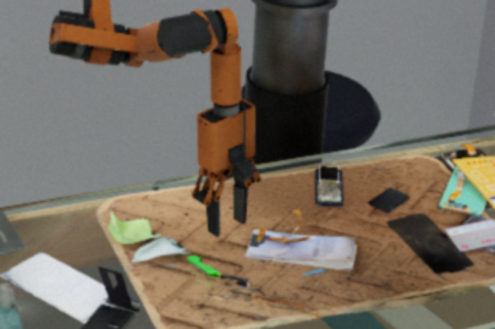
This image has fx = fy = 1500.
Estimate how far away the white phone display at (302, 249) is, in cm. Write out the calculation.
Real size ≈ 16.9 cm
Edges: (248, 245), (354, 254)
Apparent size = √((354 − 248)² + (254 − 245)²) = 106 px
Distance from the camera = focal length × real size / apparent size = 1500 × 16.9 / 106 = 239.2 cm
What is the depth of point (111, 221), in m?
2.326
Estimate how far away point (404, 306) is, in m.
2.293
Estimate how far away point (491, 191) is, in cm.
257.5
